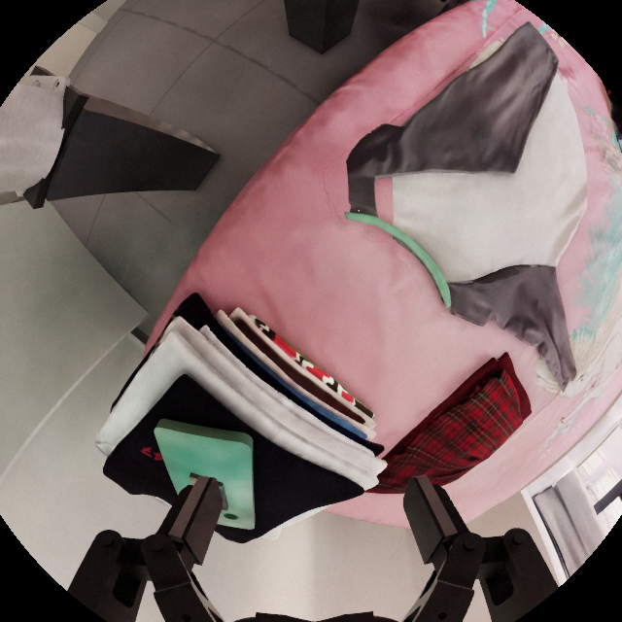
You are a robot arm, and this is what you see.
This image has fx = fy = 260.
**Distance between end-effector fingertips and the red plaid skirt near column 465, row 426 in millimetres? Leave out the unit.**
358

**Distance between end-effector fingertips and the green rectangular slab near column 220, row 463 in millimetres? Leave out the unit.**
113

**Distance between end-effector fingertips and the surface at column 522, row 271 in millimetres? Leave out the unit.**
336

**Distance between end-effector fingertips and the surface at column 286, row 419 in millimetres? Leave out the unit.**
122

**Distance between end-effector fingertips and the surface at column 267, row 164 in millimetres? Leave out the unit.**
255

